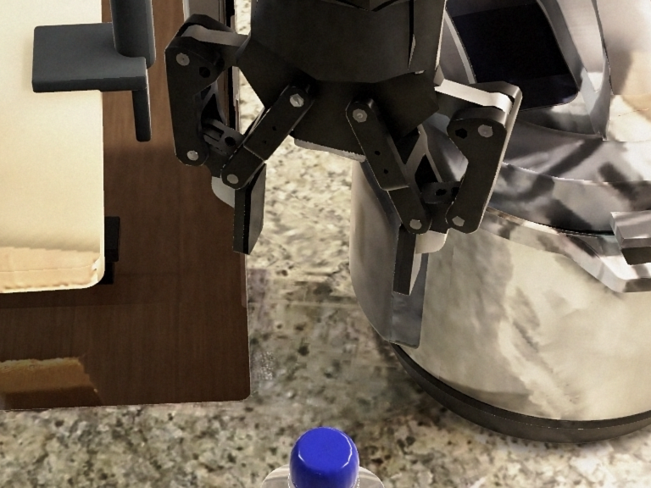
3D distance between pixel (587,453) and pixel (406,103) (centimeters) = 39.0
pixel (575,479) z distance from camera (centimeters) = 85.2
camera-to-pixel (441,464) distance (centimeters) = 85.7
